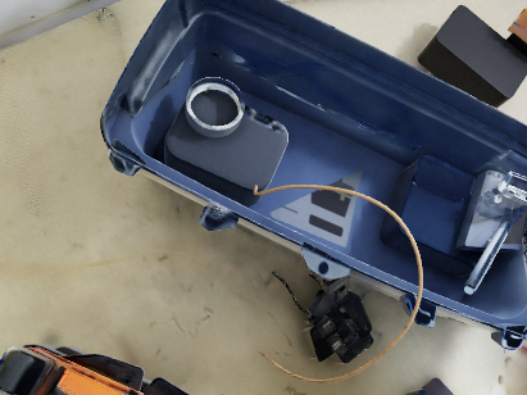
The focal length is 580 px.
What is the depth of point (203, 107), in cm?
50.6
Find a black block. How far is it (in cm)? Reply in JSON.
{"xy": [477, 51], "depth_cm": 62.6}
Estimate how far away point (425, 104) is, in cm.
52.1
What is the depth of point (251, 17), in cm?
49.6
